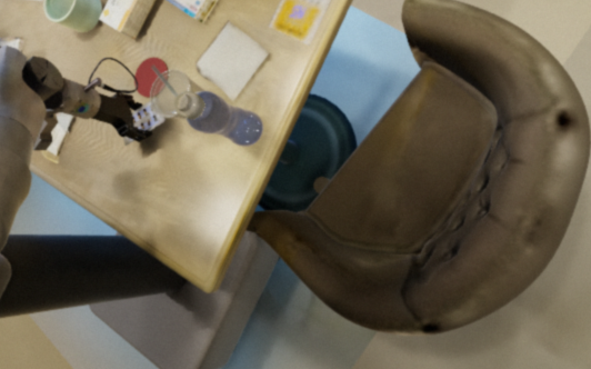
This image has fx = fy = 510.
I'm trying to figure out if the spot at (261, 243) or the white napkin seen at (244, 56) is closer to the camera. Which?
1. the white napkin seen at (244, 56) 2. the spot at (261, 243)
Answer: 1. the white napkin seen at (244, 56)
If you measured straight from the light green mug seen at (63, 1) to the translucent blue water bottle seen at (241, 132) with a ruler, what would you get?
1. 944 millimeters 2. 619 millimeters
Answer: 2. 619 millimeters
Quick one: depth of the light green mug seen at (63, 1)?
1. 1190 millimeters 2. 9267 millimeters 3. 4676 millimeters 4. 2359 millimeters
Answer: 1. 1190 millimeters
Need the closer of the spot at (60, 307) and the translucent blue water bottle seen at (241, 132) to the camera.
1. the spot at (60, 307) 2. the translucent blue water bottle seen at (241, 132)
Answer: 2. the translucent blue water bottle seen at (241, 132)
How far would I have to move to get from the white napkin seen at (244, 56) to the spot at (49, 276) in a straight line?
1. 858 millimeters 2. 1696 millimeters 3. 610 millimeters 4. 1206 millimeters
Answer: 3. 610 millimeters
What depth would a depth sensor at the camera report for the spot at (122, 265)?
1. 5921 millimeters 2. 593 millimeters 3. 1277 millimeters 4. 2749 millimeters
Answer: 3. 1277 millimeters
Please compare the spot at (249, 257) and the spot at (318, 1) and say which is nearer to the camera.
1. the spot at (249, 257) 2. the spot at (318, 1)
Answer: 2. the spot at (318, 1)
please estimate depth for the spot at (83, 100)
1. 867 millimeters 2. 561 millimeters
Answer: 1. 867 millimeters
